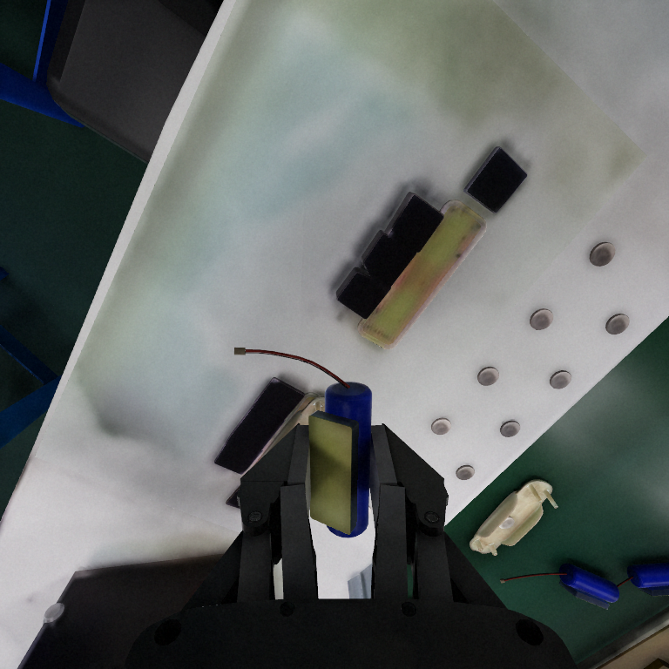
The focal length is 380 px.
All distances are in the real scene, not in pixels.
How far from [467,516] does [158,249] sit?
0.338 m

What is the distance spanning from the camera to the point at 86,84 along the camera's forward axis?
57.6cm

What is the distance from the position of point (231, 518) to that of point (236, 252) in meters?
0.226

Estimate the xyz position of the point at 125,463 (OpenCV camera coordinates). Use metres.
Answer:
(-0.158, 0.098, 0.291)

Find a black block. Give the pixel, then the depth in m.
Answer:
(270,406), 0.273 m

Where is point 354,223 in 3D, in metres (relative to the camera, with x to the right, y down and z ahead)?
(0.011, -0.065, 0.224)

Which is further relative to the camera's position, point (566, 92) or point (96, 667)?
point (96, 667)

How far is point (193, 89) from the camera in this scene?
0.629 feet

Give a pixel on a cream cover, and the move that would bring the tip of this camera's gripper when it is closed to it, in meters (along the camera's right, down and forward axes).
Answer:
(530,500), offset (0.173, 0.096, 0.174)

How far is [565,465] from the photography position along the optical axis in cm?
33.2

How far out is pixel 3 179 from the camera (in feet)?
2.714

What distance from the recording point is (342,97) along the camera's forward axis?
196mm

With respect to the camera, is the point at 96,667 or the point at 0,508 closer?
the point at 96,667

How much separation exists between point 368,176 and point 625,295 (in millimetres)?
188

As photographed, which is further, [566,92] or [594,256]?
[594,256]

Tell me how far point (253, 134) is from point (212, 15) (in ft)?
0.762

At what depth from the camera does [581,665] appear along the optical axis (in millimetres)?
477

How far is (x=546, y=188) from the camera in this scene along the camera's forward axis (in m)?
0.221

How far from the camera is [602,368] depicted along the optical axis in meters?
0.278
